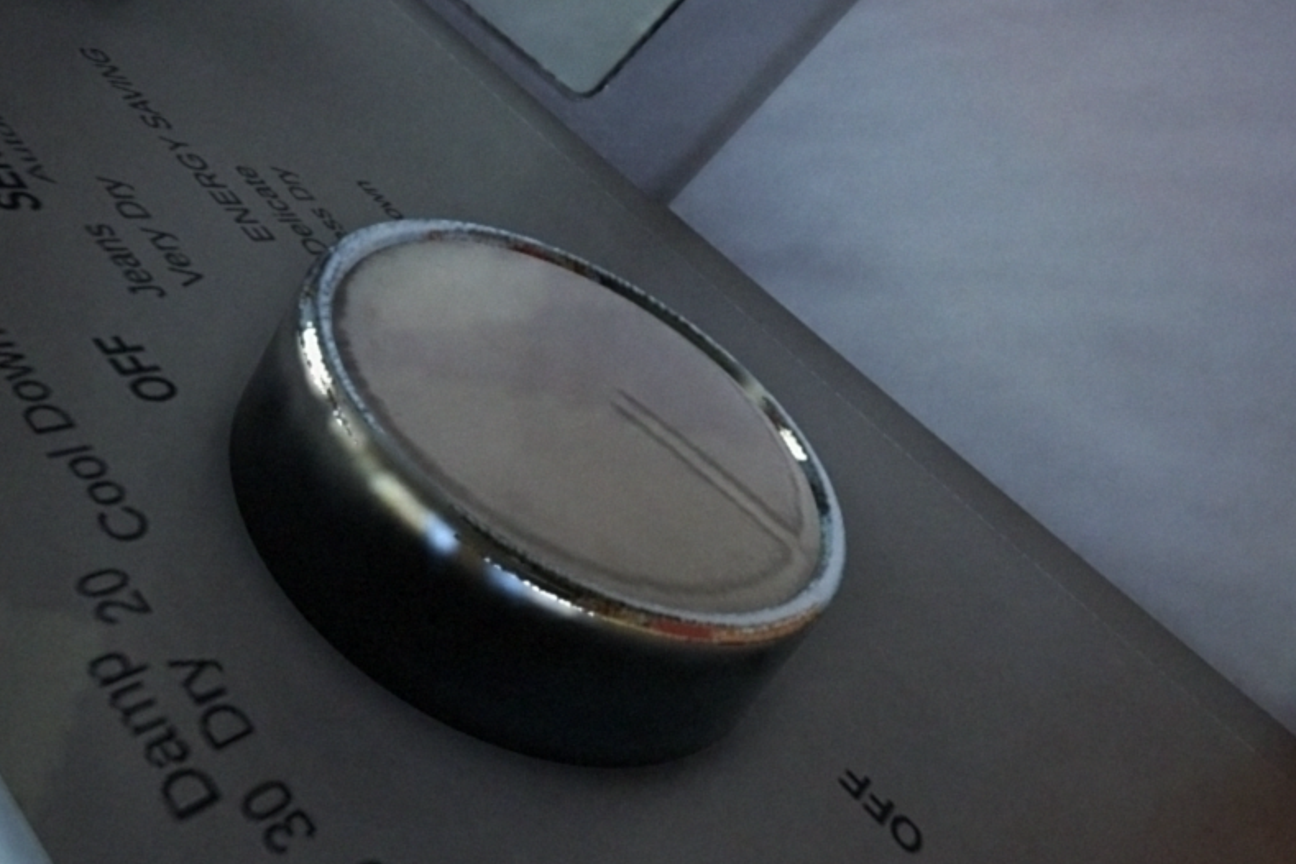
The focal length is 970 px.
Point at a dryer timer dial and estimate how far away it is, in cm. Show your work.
Position in the image: (574, 426)
Endpoints: (274, 330), (781, 668)
Apparent span = sqrt((781 - 274)^2 + (668 - 330)^2) = 609 px
Actual span: about 5.8 cm
Distance from the camera = focal length * actual span / apparent span = 970 * 5.8 / 609 = 9.2 cm
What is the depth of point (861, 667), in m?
0.126
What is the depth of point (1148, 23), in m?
0.218
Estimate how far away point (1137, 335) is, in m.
0.206
